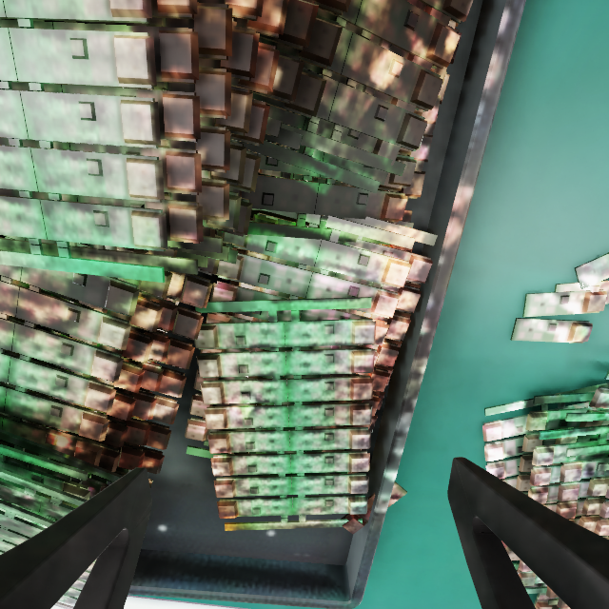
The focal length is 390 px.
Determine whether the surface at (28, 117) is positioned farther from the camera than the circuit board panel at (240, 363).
No

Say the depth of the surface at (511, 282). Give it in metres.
That's 0.16 m.

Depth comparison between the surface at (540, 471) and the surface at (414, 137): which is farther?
Looks like the surface at (540, 471).

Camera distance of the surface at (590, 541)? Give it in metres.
0.07 m, roughly.

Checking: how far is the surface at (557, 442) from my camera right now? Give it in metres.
The surface at (557, 442) sits about 0.17 m away.

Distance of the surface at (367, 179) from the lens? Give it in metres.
Maybe 0.13 m.

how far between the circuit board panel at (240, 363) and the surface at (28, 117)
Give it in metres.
I get 0.09 m.

